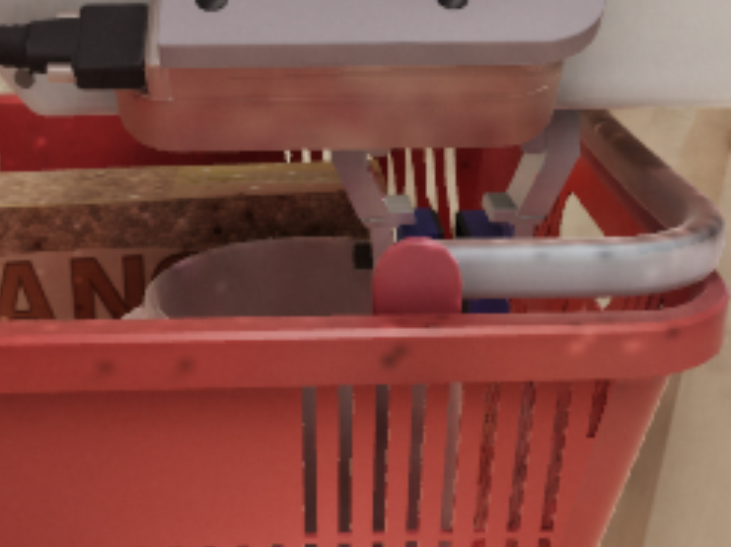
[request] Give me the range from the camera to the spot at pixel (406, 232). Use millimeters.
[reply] 269 mm
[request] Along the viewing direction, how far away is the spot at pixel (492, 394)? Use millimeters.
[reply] 381 mm
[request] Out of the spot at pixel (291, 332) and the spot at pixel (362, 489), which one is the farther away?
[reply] The spot at pixel (362, 489)
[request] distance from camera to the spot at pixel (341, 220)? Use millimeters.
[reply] 325 mm
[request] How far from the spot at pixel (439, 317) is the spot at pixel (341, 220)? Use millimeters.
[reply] 119 mm
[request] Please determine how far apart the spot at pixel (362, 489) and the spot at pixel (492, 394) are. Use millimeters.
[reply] 152 mm
